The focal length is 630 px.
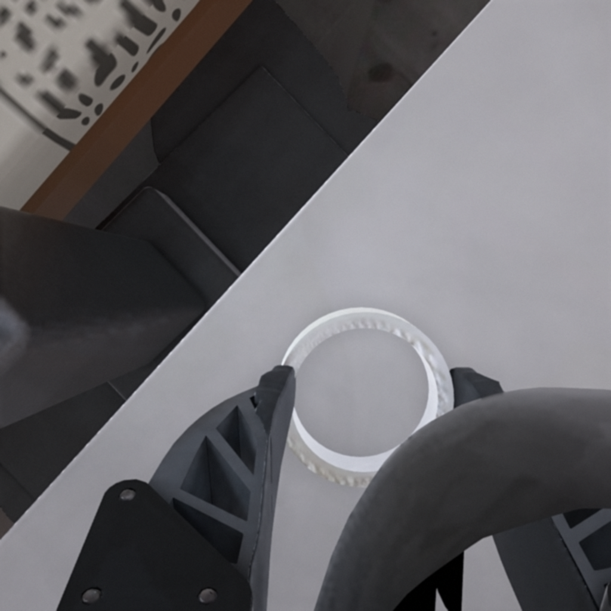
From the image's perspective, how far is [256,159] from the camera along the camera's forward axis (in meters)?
0.880

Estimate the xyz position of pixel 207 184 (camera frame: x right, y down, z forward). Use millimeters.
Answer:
(-136, -170, 883)

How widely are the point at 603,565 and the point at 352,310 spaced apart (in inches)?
3.12

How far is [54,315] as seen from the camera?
36.1 centimetres

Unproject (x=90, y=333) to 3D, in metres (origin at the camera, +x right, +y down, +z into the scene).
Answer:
(-0.142, 0.019, 0.419)

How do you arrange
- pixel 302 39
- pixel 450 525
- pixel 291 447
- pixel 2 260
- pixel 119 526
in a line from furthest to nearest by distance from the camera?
pixel 302 39, pixel 2 260, pixel 291 447, pixel 119 526, pixel 450 525

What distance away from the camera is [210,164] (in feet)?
2.895

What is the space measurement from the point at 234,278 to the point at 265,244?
0.096 m

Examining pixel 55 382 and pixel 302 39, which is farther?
pixel 302 39

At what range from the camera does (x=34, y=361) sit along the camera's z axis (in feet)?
1.184

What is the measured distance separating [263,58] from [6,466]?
683mm

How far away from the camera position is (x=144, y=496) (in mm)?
98

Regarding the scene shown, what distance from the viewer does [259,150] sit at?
88.0cm

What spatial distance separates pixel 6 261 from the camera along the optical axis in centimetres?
36.4

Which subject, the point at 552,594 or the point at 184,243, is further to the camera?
the point at 184,243

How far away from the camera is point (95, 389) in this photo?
898 millimetres

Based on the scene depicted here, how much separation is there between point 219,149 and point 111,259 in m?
0.364
